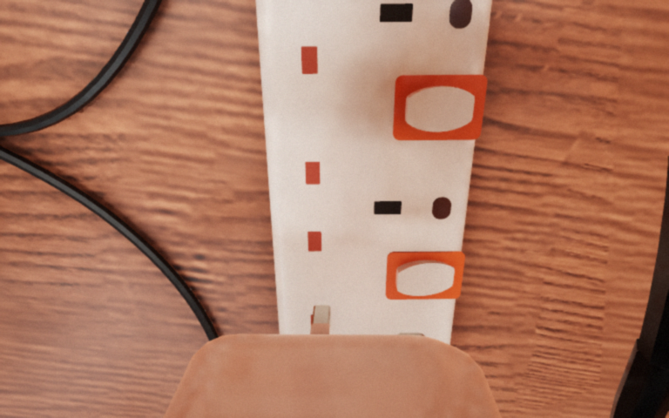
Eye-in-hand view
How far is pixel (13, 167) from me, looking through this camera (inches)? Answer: Estimated at 6 inches.
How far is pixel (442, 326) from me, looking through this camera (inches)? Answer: Estimated at 6 inches.
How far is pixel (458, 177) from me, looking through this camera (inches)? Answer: Estimated at 5 inches.
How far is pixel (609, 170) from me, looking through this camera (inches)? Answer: Estimated at 6 inches.
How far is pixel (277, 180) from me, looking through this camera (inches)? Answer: Estimated at 5 inches.
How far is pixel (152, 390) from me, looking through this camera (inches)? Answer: Estimated at 8 inches.
